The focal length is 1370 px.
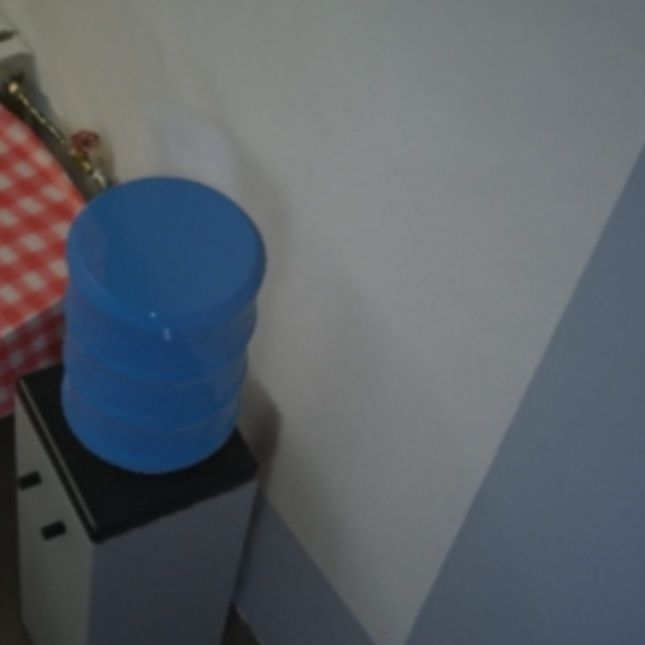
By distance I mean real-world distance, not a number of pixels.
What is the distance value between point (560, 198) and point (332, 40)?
422 mm

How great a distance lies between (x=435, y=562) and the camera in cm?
209.9

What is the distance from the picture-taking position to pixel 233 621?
9.543 feet

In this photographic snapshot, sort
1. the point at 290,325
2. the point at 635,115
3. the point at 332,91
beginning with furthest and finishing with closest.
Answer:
1. the point at 290,325
2. the point at 332,91
3. the point at 635,115

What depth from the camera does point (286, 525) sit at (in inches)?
99.51

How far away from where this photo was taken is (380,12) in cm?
166.0

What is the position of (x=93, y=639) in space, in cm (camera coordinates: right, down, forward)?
(-38.7, 53.5, 231.4)

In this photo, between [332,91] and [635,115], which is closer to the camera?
[635,115]

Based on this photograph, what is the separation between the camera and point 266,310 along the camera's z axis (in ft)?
7.354

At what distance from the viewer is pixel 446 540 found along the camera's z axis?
2.043 metres

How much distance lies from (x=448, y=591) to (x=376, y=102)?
0.789m

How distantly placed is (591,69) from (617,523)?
57.8 cm

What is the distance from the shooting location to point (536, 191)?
1549mm

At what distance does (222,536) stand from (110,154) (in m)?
0.747

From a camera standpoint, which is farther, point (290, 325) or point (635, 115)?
point (290, 325)

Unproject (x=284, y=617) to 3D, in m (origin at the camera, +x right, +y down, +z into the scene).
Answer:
(-0.076, 0.585, 2.720)

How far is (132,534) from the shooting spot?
2084mm

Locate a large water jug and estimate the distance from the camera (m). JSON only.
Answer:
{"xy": [165, 374], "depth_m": 1.842}
